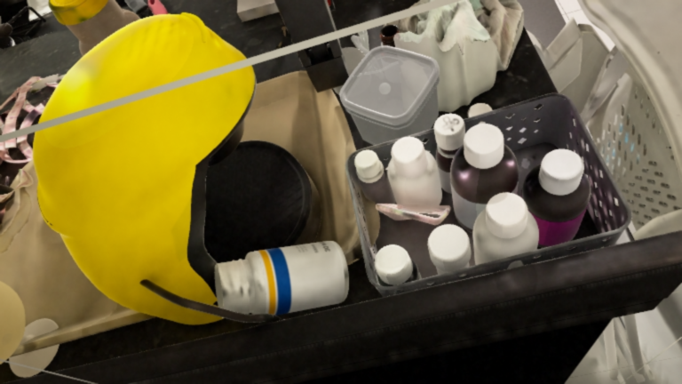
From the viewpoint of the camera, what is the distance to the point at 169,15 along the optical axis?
1.155 feet

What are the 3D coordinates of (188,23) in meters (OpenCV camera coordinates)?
(-0.107, -0.118, 0.346)

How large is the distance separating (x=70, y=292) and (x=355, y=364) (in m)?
0.332

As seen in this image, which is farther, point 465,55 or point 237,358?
point 465,55

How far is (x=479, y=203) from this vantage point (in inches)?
15.40

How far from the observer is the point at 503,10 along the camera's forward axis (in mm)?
548

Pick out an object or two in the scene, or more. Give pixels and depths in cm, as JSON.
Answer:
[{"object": "clear plastic tub", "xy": [416, 124], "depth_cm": 48.6}, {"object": "white medicine bottle", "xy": [516, 224], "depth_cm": 34.0}, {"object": "white pill bottle", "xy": [288, 289], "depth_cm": 40.2}]

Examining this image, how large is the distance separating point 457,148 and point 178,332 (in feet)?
1.052

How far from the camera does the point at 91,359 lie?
19.59 inches

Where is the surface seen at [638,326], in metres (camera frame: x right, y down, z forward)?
(0.790, 0.358, 1.311)

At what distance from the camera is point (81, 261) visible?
39.1 cm

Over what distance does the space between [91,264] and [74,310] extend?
18.2 cm

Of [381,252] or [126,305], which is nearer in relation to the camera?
[381,252]

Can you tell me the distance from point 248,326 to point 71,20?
1.332ft

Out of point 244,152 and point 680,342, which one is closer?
point 244,152

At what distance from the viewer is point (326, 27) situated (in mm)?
449

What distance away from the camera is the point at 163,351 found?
0.389m

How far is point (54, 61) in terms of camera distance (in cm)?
78.0
